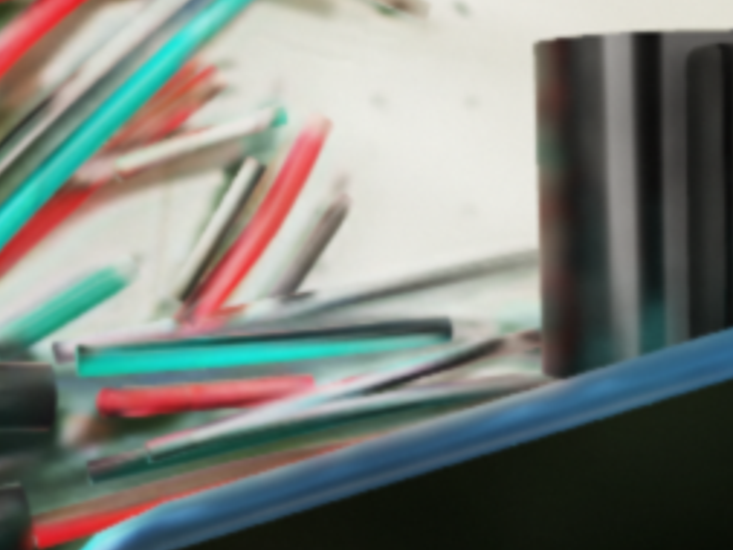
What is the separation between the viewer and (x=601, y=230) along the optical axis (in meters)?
0.095

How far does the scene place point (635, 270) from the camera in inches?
3.74

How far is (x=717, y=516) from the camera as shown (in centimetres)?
8.7

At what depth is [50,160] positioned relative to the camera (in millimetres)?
131

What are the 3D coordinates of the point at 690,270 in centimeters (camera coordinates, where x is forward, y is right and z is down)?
(9.5, 2.1, 0.0)

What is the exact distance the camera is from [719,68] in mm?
92

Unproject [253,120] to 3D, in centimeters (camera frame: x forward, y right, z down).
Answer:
(14.2, -1.1, -1.5)

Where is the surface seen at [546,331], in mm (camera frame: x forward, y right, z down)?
(100, 12, 4)

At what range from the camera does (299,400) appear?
0.132 m

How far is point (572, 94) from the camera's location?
96 mm

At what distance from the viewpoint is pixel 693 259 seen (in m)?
0.095

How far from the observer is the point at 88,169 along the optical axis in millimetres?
138
